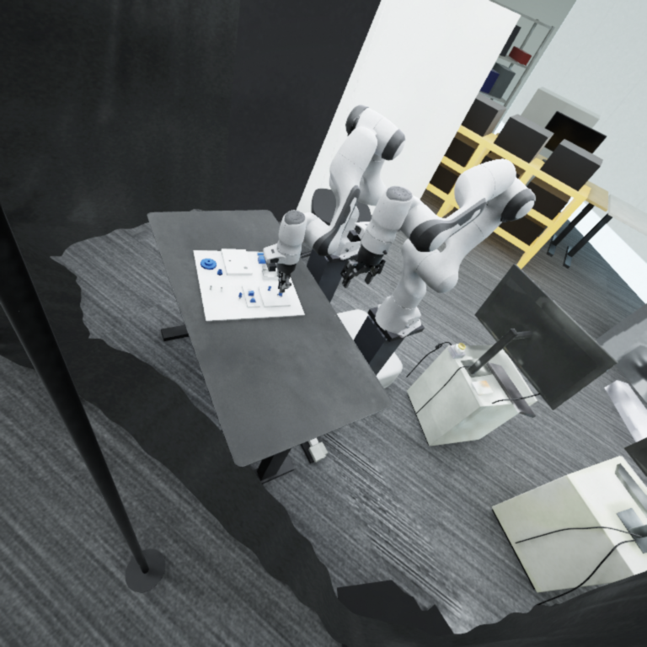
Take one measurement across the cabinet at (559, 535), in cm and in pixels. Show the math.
Real span ≈ 60.0 cm
Edges: (515, 554), (635, 503)
Span in pixels = √((635 - 515)² + (554 - 503)²) = 130 px
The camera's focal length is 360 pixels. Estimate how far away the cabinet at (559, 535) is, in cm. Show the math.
Distance = focal length × real span / span in pixels = 360 × 60.0 / 130 = 166.2 cm
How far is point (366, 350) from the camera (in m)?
1.621
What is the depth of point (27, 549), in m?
1.310
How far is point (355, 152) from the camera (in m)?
1.135
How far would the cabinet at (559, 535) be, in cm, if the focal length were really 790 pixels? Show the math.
Distance = focal length × real span / span in pixels = 790 × 60.0 / 130 = 364.6 cm
